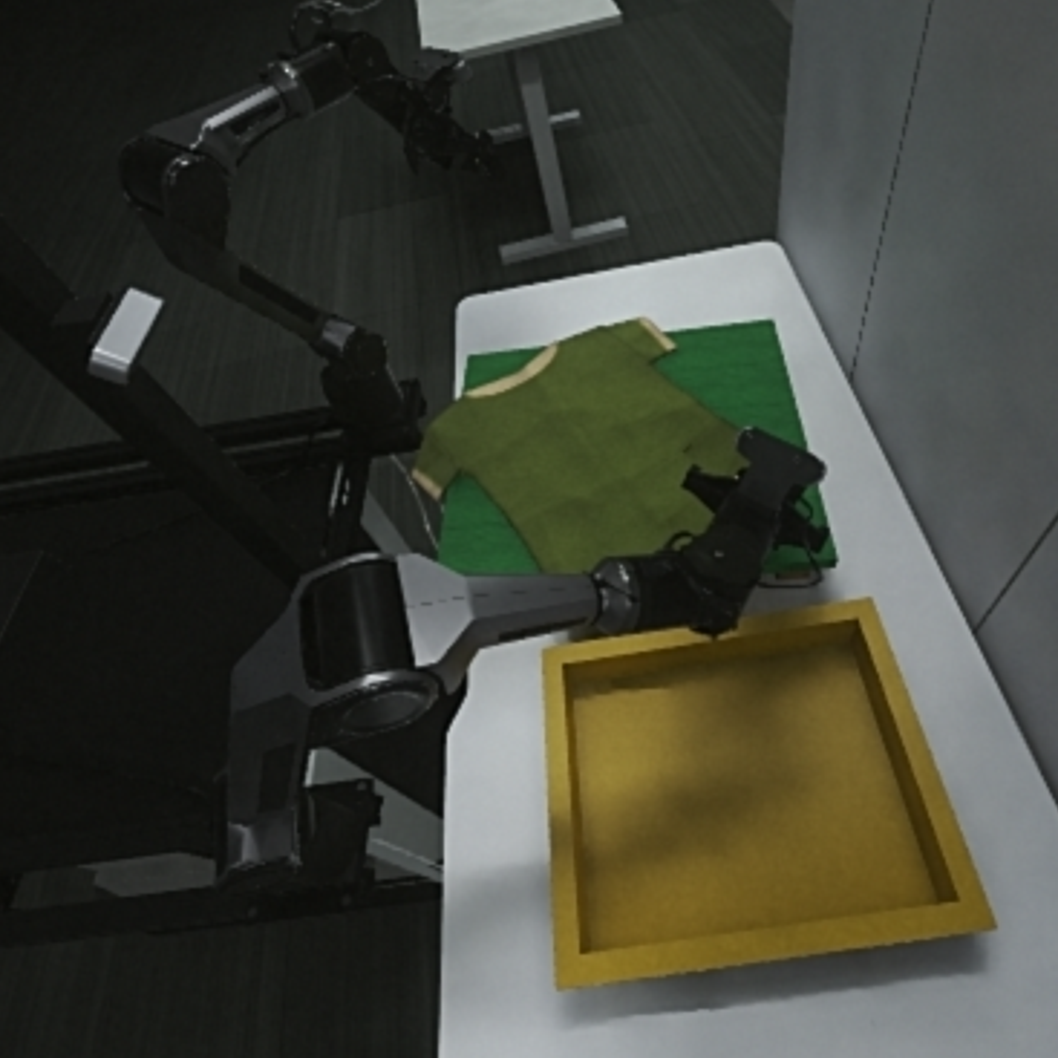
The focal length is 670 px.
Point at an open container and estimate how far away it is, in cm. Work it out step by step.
Location: (811, 759)
Edges: (548, 816), (933, 763)
Size in pixels = √((933 − 548)² + (816 − 763)²) = 389 px
Physical size ≈ 35.9 cm
Depth = focal length × physical size ÷ size in pixels = 670 × 35.9 ÷ 389 = 61.8 cm
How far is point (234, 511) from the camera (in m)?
0.70
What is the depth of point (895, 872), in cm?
61.8
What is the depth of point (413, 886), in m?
1.25
